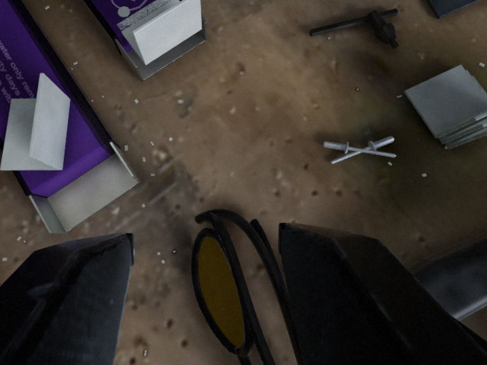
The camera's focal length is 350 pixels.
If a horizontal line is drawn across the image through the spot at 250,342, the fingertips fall above it.
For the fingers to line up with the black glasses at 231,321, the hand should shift 0.5 in to the right.
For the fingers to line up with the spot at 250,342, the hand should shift 0.8 in to the right.
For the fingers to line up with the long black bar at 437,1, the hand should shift 6.2 in to the right.
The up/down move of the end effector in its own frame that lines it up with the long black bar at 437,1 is 2.9 in up.
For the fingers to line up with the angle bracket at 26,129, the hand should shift 3.9 in to the left.
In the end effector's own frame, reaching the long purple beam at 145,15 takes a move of 1.4 in to the left, 2.5 in up and 6.3 in forward.
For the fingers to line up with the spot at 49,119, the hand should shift 3.1 in to the left.
